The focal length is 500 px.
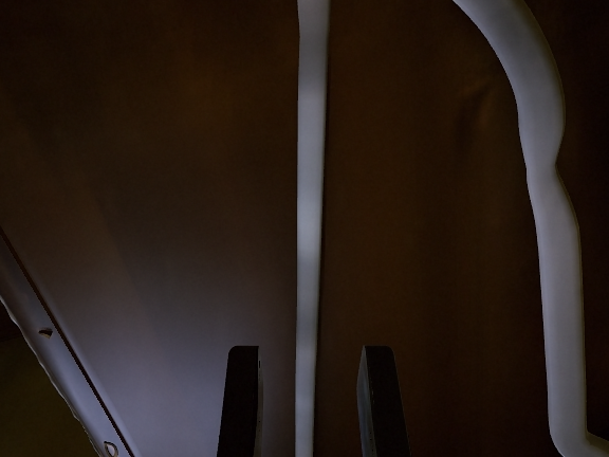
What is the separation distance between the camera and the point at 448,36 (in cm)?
12.3

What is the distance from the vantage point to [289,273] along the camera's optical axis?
0.517 ft

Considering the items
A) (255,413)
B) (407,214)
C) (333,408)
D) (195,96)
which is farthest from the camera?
(333,408)

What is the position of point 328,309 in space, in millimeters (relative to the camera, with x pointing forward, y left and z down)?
(167, -8, 27)

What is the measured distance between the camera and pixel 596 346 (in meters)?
0.186

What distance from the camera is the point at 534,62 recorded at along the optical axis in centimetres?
11.6

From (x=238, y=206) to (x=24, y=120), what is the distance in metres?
0.058

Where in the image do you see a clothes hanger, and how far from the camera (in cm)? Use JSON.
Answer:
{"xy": [558, 296], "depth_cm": 14.7}

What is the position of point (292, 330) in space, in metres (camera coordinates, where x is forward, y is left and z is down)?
(0.171, 0.004, 0.035)

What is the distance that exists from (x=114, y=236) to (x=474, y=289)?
0.114 meters

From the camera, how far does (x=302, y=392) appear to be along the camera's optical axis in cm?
18.4

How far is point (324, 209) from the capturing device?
14.6 cm

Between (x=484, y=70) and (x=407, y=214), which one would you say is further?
(x=407, y=214)

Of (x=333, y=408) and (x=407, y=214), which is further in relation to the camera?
(x=333, y=408)

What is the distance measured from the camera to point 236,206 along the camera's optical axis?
0.143 metres

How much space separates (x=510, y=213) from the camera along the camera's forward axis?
15.2 centimetres

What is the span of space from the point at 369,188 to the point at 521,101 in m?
0.044

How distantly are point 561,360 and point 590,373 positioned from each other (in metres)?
0.049
